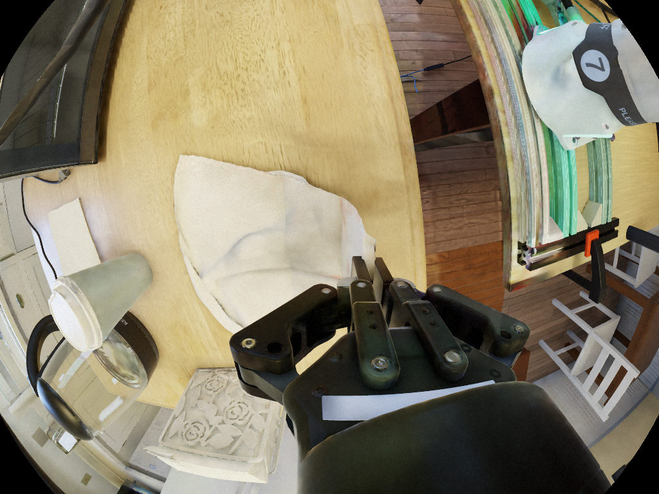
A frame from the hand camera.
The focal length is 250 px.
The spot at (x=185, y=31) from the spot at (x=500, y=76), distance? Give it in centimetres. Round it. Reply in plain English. Around 41 centimetres, point to point.
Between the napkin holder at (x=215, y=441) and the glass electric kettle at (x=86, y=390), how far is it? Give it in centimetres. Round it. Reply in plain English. ~19 centimetres
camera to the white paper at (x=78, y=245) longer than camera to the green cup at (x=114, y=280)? yes
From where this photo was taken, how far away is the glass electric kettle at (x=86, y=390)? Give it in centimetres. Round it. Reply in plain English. The depth is 18 centimetres.
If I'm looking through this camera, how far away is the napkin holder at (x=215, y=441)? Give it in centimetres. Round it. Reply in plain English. 21 centimetres or so.
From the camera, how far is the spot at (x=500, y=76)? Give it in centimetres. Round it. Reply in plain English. It's roughly 23 centimetres from the lens.
